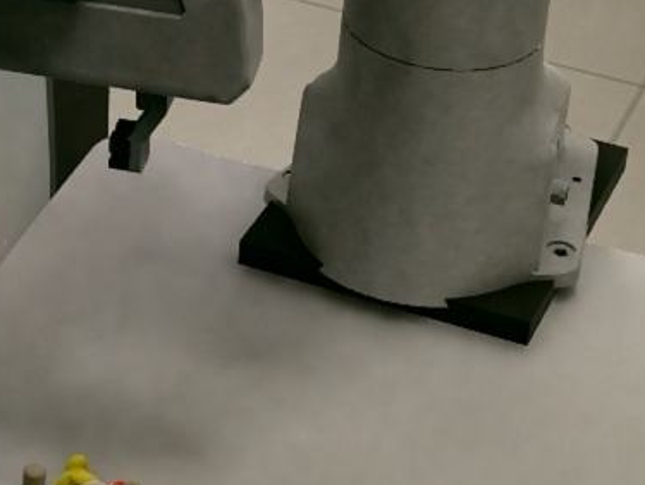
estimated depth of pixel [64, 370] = 4.4 feet
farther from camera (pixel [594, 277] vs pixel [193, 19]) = Pixel [594, 277]
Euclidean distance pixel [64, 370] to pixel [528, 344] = 0.8 feet
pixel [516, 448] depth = 4.3 feet
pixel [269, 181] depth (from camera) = 4.8 feet
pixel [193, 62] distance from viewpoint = 3.5 feet
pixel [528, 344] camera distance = 4.6 feet
